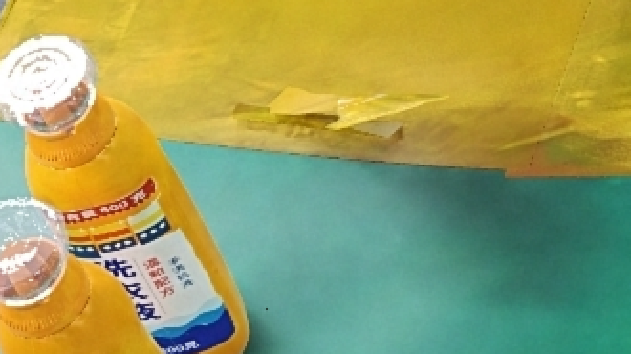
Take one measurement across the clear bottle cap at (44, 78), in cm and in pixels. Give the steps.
Physical span ~ 6.4 cm
Edge pixels: (31, 133), (56, 34)
Span in pixels = sqrt((56 - 31)**2 + (133 - 34)**2) = 102 px
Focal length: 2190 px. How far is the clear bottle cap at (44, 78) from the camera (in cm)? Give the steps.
Distance from the camera = focal length * physical span / span in pixels = 2190 * 6.4 / 102 = 137.4 cm
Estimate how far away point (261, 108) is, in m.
1.607
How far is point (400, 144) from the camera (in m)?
1.549
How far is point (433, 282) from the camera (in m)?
1.474
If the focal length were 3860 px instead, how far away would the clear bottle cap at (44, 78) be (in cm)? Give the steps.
Distance from the camera = focal length * physical span / span in pixels = 3860 * 6.4 / 102 = 242.2 cm
